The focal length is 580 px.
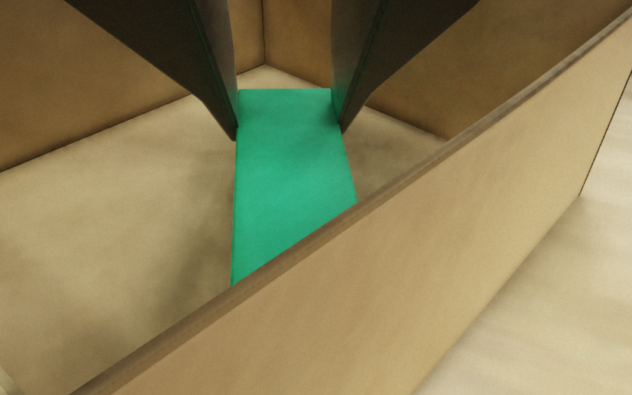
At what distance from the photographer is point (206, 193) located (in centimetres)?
17.9

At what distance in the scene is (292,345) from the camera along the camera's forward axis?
6.6cm

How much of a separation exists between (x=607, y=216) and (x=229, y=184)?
0.393 ft

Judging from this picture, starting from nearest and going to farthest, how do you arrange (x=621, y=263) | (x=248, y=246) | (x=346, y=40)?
(x=248, y=246) < (x=346, y=40) < (x=621, y=263)

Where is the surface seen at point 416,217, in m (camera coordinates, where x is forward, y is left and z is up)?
(0.077, -0.013, -0.003)

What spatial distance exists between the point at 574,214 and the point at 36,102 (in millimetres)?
173

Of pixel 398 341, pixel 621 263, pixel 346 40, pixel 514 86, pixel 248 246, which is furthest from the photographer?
pixel 514 86

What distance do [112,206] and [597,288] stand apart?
0.139 m

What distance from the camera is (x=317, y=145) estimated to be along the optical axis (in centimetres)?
15.2

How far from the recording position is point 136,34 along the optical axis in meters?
0.110

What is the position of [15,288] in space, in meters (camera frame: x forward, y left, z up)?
(0.146, 0.074, -0.022)

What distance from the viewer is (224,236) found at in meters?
0.164

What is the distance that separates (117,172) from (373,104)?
0.323ft

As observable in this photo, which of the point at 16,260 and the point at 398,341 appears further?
the point at 16,260

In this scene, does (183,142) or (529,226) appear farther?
(183,142)

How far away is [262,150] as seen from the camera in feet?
0.490

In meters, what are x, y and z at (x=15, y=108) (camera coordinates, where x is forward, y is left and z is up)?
(0.182, 0.092, 0.028)

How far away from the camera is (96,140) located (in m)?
0.203

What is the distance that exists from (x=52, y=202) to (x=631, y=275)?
168mm

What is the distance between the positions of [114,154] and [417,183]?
5.80 inches

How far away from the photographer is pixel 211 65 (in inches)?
4.89

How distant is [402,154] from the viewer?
0.201 metres

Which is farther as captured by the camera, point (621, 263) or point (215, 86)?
point (621, 263)
